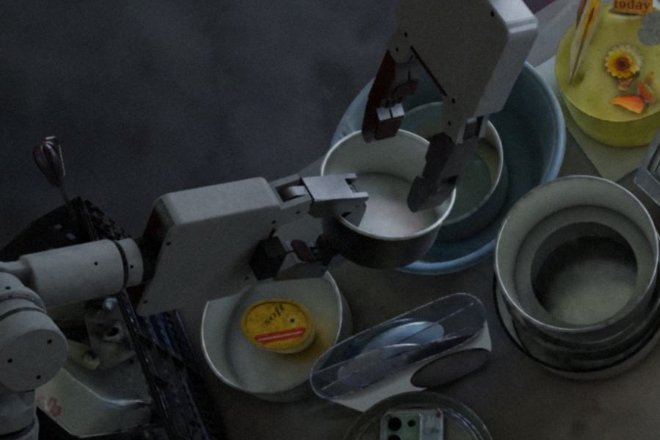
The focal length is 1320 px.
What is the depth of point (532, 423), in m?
1.651
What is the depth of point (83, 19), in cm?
290.6
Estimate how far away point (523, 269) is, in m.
1.634
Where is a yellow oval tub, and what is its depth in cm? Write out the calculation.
Pixel: (263, 325)
Edges: (240, 326), (313, 326)
Span in pixels = 313 − 240 = 73 px
Actual span ≈ 10.1 cm
Distance = focal length × actual span ÷ span in pixels = 1320 × 10.1 ÷ 73 = 182.6 cm
